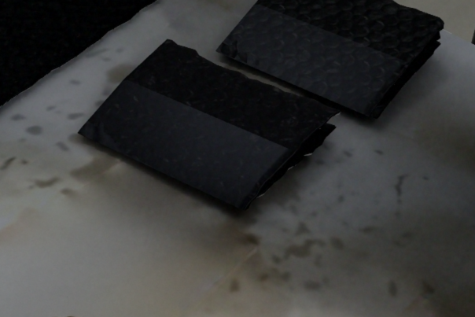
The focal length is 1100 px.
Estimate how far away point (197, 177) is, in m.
0.699
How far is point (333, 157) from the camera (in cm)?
74.4
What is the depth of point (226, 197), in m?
0.692
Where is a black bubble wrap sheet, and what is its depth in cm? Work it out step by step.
Pixel: (194, 141)
Edges: (121, 81), (298, 163)
Apparent span = √((298 − 121)² + (163 − 81)²) = 195 px
Actual span ≈ 13.4 cm
Distance = focal length × actual span / apparent span = 1100 × 13.4 / 195 = 75.6 cm
